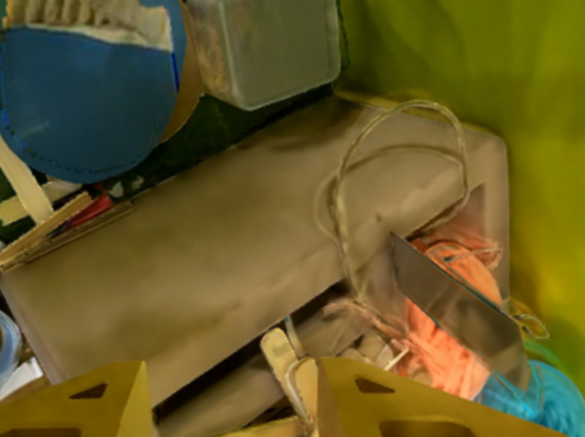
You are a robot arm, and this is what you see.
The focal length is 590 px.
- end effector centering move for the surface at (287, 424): Right: 2 cm and down: 10 cm.
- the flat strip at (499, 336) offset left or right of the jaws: Right: 10 cm.
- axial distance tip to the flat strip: 11 cm.
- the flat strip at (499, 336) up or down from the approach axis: Down.
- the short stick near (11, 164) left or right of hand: Left.
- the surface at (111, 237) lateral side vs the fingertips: Left.
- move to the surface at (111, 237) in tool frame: Left: 5 cm, down: 6 cm and forward: 13 cm.
